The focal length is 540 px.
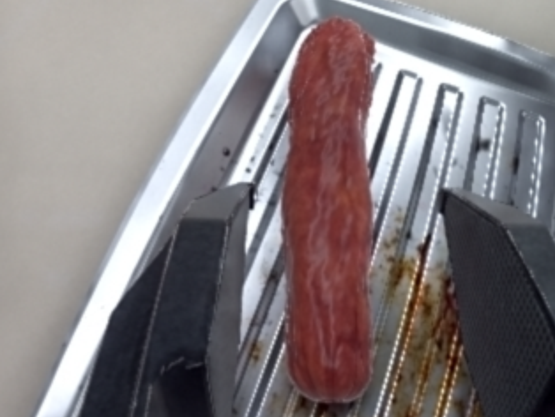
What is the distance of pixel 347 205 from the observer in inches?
4.28

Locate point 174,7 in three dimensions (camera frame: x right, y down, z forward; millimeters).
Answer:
(-33, -62, 161)

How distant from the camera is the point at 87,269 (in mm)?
121

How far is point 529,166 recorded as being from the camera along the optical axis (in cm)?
13.4

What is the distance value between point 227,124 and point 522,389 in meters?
0.090

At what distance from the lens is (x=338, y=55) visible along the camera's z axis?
12.3 cm

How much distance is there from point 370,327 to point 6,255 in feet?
0.286

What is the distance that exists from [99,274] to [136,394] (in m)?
0.062

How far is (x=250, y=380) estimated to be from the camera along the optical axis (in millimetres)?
108

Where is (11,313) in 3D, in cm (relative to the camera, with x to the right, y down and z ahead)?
(-6.2, 2.5, 11.6)

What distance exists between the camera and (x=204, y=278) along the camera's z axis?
0.066 m

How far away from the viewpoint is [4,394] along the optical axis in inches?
4.21

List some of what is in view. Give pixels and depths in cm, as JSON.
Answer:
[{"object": "red sausage", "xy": [329, 290], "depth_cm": 9.9}]

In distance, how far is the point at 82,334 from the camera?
104 mm

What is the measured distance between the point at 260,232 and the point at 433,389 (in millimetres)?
52
